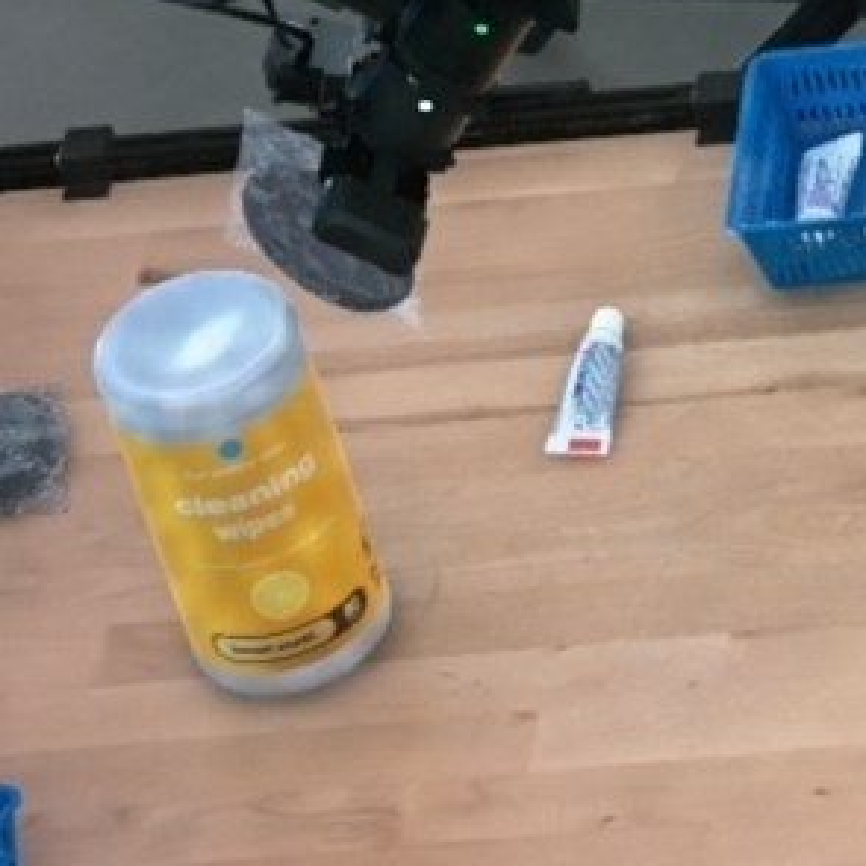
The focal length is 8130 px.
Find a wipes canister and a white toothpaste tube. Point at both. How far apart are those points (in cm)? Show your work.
Wipes canister: pixel (234, 522), depth ≈ 421.2 cm
White toothpaste tube: pixel (587, 431), depth ≈ 440.3 cm
Gap across the image ≈ 17.5 cm
Depth gap = 440.3 - 421.2 = 19.1 cm
Distance = √(gap across the image² + depth gap²) = √(17.5² + 19.1²) = 25.9 cm
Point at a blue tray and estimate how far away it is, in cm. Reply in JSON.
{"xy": [755, 189], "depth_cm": 448.6}
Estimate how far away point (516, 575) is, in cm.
433.5
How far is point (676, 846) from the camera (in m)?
4.150
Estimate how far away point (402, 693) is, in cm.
427.9
